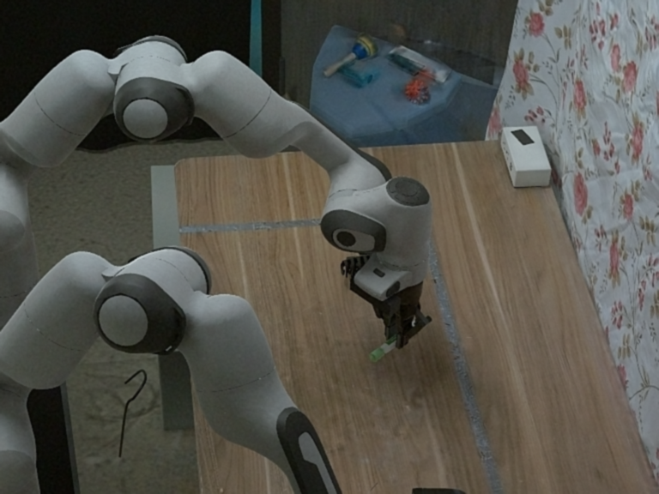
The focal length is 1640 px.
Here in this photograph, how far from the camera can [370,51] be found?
436.5 centimetres

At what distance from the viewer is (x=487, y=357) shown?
2.90 metres

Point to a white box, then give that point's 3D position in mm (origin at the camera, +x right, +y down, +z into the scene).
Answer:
[530, 149], at (399, -193, 3255)

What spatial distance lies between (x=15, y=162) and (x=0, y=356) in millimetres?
525

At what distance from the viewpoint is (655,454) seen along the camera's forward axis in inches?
106.10

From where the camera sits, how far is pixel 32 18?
14.309 ft

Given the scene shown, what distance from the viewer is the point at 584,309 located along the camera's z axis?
2990 mm

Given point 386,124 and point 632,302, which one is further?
point 386,124

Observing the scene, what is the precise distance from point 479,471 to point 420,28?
2152 millimetres

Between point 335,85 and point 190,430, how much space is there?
1.01 metres

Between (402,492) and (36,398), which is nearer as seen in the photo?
(402,492)

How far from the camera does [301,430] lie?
6.983 feet

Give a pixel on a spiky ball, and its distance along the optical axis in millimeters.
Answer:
(417, 89), 4226 millimeters

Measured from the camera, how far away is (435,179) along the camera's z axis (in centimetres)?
325.4

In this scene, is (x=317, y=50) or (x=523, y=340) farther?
(x=317, y=50)

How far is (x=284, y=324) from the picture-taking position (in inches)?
115.97

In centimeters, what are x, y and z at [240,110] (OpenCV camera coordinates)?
(-13.7, -21.1, 252.7)

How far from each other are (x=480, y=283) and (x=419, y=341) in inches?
7.66

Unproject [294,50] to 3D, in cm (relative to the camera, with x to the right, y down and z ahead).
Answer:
(-9.7, -55.2, 460.7)
